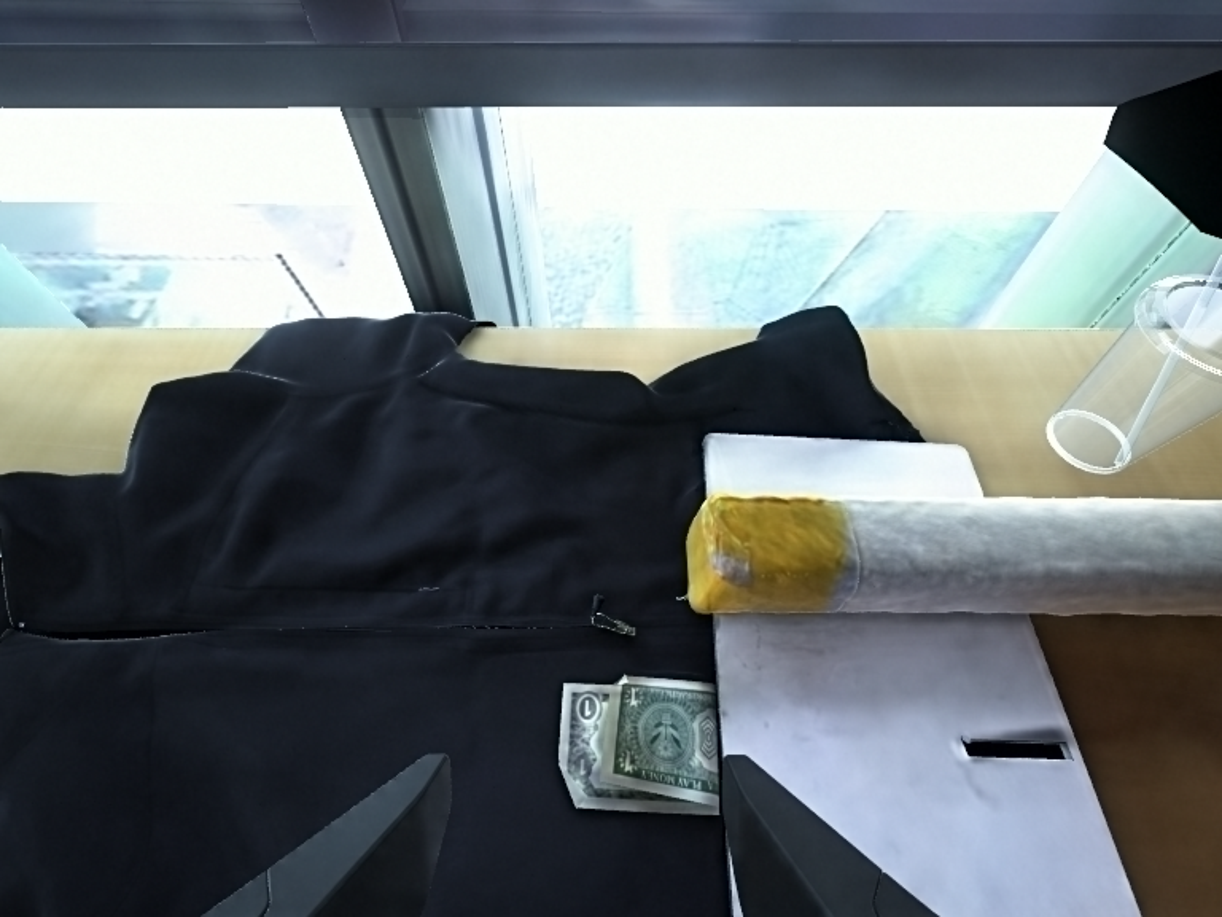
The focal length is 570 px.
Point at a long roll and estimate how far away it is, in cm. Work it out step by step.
Pixel: (769, 532)
Opposite edges: (949, 611), (950, 498)
Apparent size = √((950 - 949)² + (611 - 498)²) = 113 px
Physical size ≈ 6.7 cm
Depth = focal length · physical size / apparent size = 570 · 6.7 / 113 = 33.8 cm
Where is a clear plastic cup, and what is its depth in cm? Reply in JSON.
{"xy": [1113, 430], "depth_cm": 40.9}
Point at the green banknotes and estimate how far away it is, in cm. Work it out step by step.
Pixel: (611, 769)
Opposite edges: (560, 740), (717, 747)
Apparent size = √((717 - 560)² + (747 - 740)²) = 157 px
Physical size ≈ 8.6 cm
Depth = focal length · physical size / apparent size = 570 · 8.6 / 157 = 31.2 cm
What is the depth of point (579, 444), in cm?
42.0
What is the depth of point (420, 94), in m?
0.404
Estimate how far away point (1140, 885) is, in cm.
30.4
